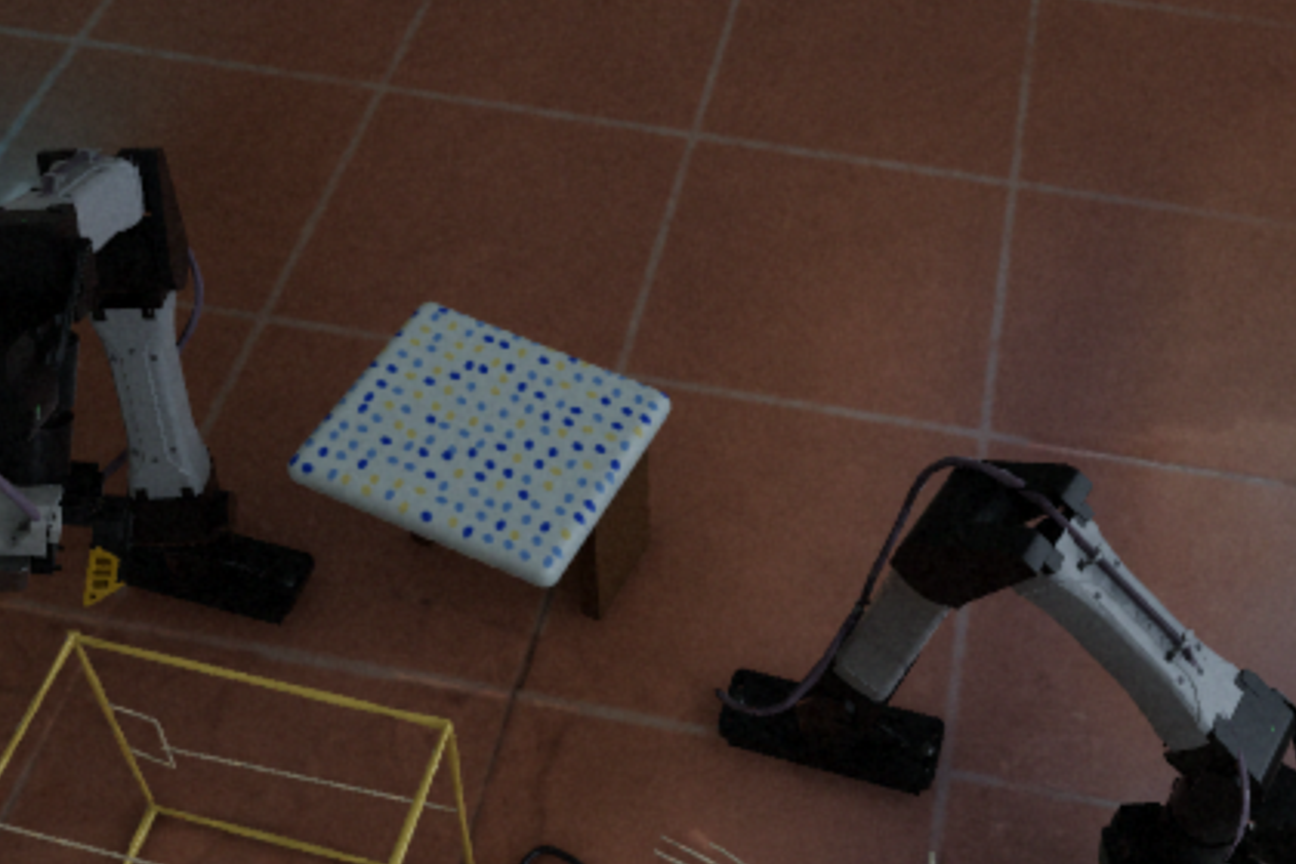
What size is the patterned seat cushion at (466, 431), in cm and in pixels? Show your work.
Real size ≈ 25.6 cm
Edges: (355, 384), (613, 495)
Size in the image = sqrt((613 - 355)^2 + (495 - 384)^2) = 281 px
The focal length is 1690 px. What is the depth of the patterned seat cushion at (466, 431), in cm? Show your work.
Distance from the camera = focal length * real size / size in the image = 1690 * 25.6 / 281 = 154.0 cm
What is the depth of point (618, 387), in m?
1.50
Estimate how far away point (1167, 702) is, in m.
1.19
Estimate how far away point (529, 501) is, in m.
1.42
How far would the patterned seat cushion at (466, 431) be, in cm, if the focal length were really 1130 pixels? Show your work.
Distance from the camera = focal length * real size / size in the image = 1130 * 25.6 / 281 = 102.9 cm
